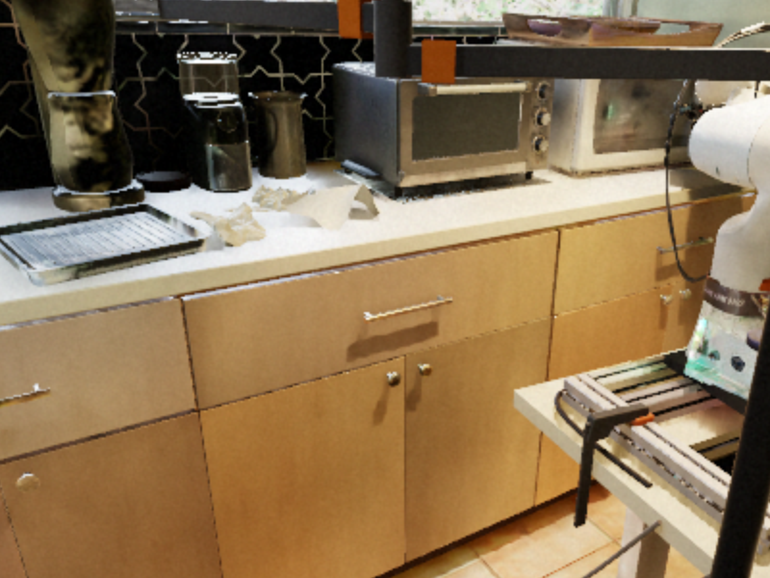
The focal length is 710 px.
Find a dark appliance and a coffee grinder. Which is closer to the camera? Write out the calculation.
Dark appliance: pixel (83, 120), depth ≈ 132.2 cm
Coffee grinder: pixel (220, 153), depth ≈ 150.5 cm
Compare the depths: 132.2 < 150.5
Closer: dark appliance
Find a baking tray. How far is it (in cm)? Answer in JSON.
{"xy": [41, 276], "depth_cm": 103.9}
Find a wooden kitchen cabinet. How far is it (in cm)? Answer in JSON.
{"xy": [370, 315], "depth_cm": 133.8}
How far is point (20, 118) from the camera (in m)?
1.457
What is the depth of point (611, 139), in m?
1.773
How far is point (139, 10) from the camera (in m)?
1.562
